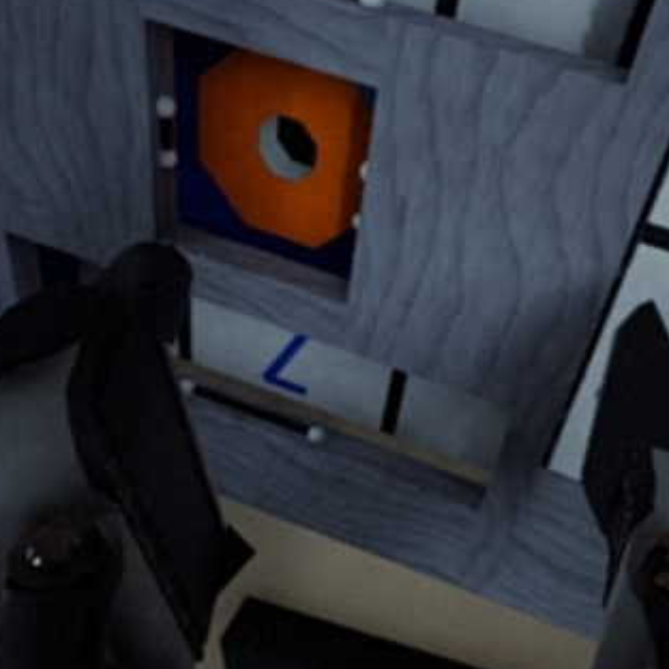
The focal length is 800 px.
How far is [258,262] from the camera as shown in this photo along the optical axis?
16.9 centimetres

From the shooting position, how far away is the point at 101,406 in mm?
88

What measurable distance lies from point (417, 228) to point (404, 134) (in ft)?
0.055

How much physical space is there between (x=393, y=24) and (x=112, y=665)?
101 mm

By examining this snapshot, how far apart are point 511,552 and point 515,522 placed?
0.010m

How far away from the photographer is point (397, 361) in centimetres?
16.3

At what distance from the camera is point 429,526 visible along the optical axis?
0.184m

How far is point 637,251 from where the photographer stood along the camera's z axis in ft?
0.428

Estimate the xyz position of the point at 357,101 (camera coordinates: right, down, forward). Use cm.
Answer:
(0.5, -4.3, 15.5)

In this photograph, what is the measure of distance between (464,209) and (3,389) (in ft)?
0.269

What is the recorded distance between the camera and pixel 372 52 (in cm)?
13.3

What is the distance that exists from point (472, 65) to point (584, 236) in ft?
0.108

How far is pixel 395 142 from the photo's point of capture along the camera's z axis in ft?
0.455

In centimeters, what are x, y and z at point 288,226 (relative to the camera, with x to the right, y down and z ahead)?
(-0.9, -2.3, 17.6)

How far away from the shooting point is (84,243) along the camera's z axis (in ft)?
0.592

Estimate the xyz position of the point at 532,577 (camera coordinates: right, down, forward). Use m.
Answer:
(0.047, 0.057, 0.180)

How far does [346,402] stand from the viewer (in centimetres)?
19.6
